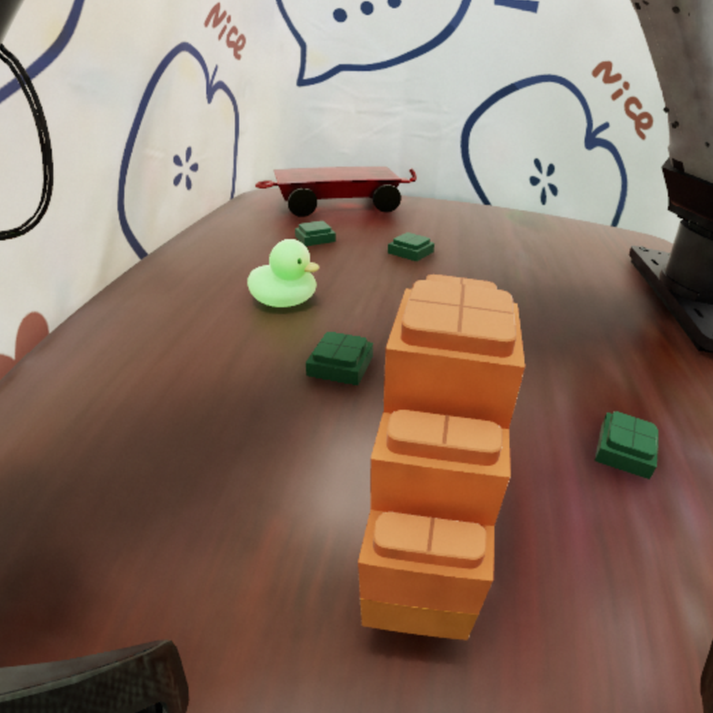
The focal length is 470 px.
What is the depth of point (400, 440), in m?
0.102
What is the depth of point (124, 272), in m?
0.363
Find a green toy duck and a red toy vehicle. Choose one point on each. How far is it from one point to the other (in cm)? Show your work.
Green toy duck: at (283, 265), depth ≈ 29.9 cm
Red toy vehicle: at (290, 183), depth ≈ 47.2 cm
Gap across the image ≈ 14.9 cm
Depth gap = 47.2 − 29.9 = 17.3 cm
Straight-line distance = √(gap across the image² + depth gap²) = √(14.9² + 17.3²) = 22.8 cm
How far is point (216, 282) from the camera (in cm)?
35.3
